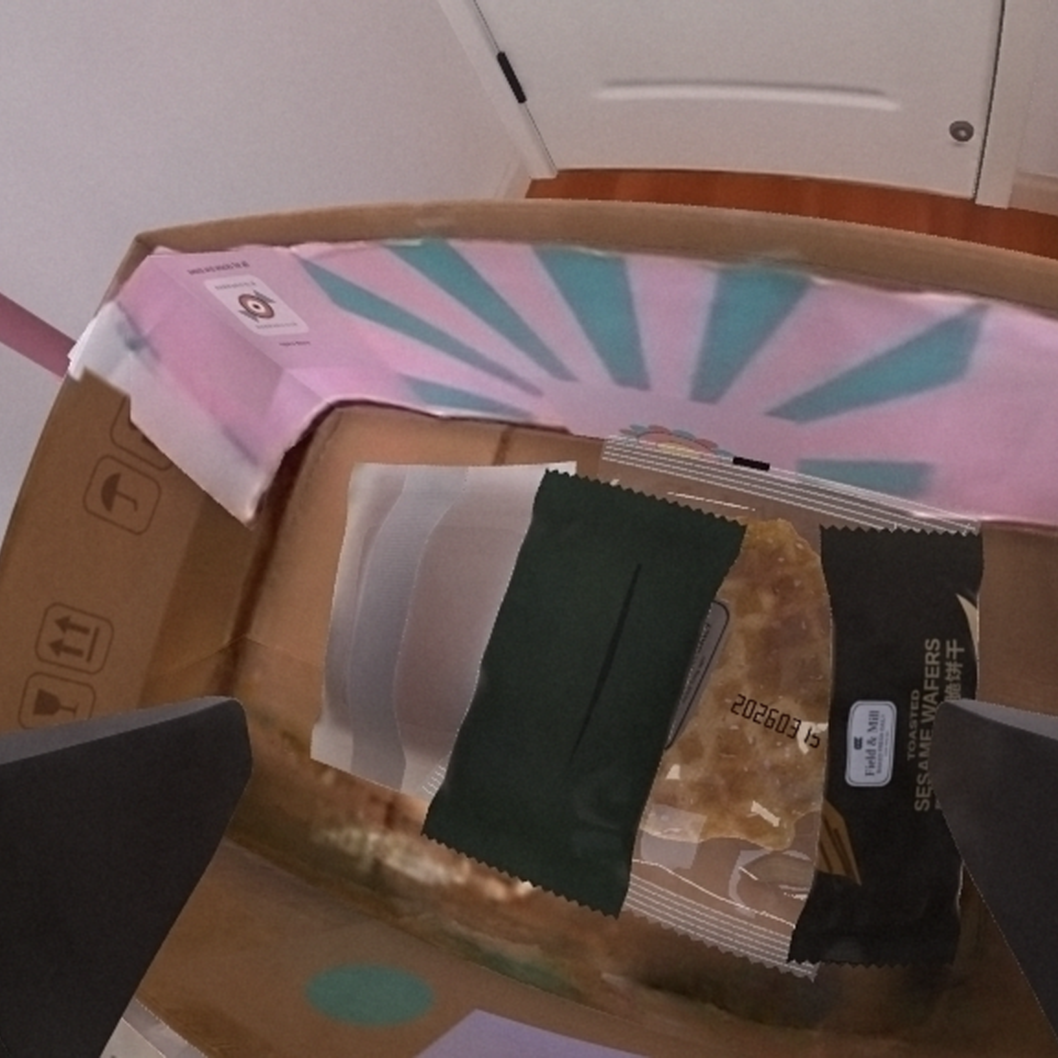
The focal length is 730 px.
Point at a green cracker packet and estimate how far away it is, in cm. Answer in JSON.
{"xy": [564, 755], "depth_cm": 15.2}
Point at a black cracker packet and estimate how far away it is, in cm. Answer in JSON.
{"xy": [880, 597], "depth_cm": 15.1}
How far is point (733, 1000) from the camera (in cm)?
16.3
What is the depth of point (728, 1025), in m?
0.161
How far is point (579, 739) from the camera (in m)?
0.153
